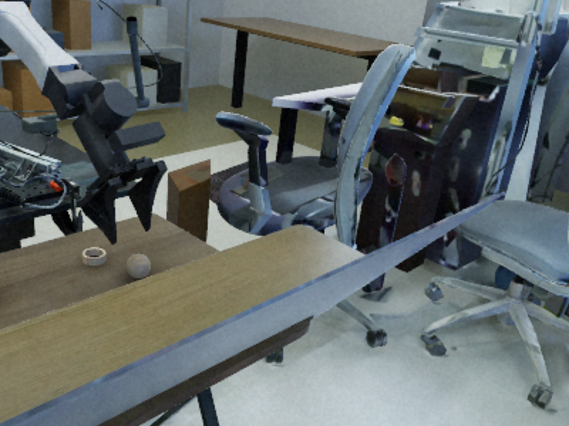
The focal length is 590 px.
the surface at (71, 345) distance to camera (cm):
61
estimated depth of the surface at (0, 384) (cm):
54
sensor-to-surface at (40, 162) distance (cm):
123
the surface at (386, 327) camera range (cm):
221
